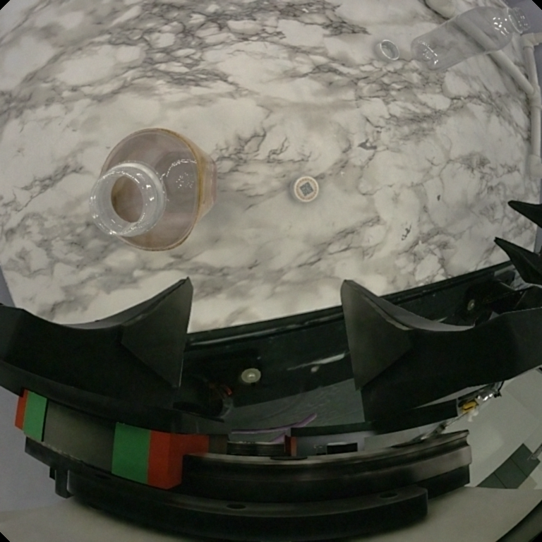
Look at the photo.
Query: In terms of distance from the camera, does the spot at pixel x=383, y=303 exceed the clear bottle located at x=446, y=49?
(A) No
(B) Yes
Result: A
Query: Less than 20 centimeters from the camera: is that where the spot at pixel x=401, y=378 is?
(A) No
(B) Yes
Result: B
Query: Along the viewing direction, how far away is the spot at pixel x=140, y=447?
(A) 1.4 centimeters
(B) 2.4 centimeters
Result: B
